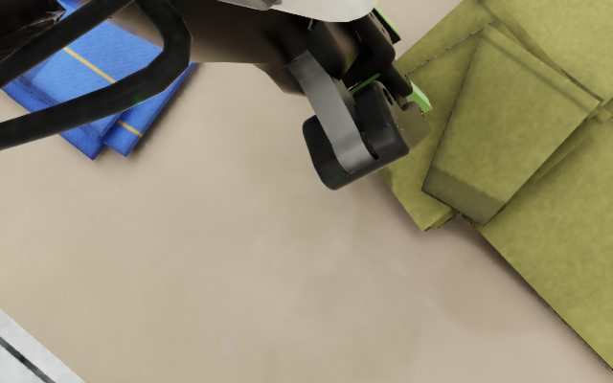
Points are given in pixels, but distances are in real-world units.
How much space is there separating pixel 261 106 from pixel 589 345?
0.220 metres

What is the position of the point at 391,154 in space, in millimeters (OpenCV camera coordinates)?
(24, -10, 143)

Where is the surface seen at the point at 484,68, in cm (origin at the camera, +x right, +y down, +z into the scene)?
(8.3, -5.7, 24.0)

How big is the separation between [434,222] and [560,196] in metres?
0.064

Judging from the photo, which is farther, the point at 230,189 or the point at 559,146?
the point at 230,189

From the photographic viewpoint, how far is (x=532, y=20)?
276mm

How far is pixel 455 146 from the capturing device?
0.248 m

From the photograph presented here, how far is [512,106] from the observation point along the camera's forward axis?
235mm

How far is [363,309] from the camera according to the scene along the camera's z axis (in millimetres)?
277

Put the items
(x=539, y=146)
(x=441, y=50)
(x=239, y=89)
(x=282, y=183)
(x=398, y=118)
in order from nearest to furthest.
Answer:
(x=398, y=118), (x=539, y=146), (x=441, y=50), (x=282, y=183), (x=239, y=89)

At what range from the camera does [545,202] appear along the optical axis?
25.7cm

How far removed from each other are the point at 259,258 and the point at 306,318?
43 mm

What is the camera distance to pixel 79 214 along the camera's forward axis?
31.3cm

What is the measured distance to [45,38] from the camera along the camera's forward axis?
8.5 cm

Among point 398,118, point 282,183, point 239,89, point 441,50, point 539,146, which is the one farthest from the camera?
point 239,89

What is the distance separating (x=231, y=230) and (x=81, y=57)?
0.145 meters

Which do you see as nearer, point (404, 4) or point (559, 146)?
point (559, 146)

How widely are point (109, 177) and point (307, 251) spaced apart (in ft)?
0.432

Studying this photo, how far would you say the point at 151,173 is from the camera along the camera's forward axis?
0.315m

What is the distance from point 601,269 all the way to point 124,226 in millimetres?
261

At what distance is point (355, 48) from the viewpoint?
15.9cm

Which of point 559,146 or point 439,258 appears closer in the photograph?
point 559,146

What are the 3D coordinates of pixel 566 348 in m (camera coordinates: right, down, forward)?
(0.131, 0.079, 0.260)
